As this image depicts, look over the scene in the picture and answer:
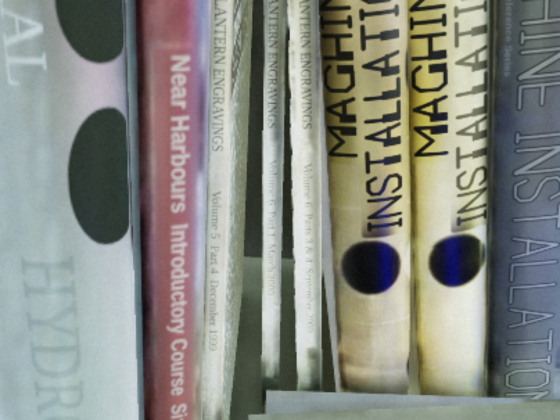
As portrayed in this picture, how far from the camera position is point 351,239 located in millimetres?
259

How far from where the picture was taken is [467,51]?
23.0 centimetres

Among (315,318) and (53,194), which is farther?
(315,318)

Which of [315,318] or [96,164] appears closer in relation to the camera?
[96,164]

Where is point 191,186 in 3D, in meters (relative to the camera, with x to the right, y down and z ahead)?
(-0.024, -0.007, 0.186)

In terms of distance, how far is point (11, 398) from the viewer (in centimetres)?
19.3

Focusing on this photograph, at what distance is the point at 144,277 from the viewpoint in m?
0.199

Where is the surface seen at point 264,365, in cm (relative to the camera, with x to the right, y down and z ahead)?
(-0.7, 6.4, 28.8)

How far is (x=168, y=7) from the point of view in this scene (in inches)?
6.37

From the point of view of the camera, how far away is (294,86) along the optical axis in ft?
0.749

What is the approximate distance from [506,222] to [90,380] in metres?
0.158

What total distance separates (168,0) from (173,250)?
7.0cm

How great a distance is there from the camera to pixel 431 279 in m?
0.270

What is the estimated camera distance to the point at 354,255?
0.262 meters

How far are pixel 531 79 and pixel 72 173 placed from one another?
0.157 meters

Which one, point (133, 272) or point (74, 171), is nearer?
point (74, 171)

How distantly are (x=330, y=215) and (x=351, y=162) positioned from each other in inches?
0.98
